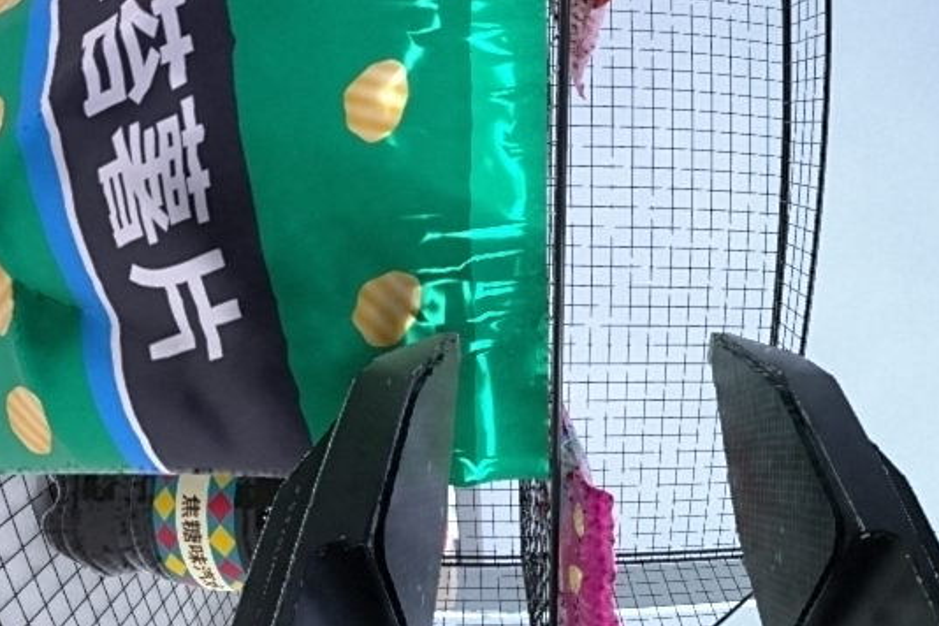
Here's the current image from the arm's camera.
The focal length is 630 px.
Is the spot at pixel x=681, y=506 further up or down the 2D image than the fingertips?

down

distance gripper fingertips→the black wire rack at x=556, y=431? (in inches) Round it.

5 in

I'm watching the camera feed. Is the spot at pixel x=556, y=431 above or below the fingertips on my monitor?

below

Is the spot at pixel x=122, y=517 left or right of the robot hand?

left

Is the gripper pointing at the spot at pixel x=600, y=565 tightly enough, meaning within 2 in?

no

